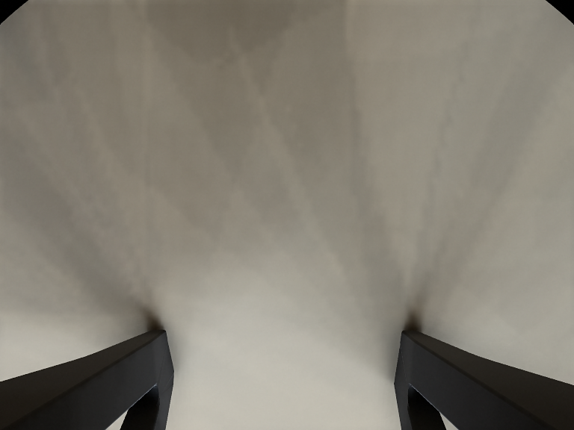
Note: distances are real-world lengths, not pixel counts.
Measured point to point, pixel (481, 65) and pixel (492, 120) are 1.0 cm apart.
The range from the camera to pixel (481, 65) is 9.0 cm.
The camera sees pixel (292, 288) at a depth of 11.5 cm.
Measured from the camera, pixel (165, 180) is 10.3 cm away.
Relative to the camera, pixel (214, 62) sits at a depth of 9.1 cm.
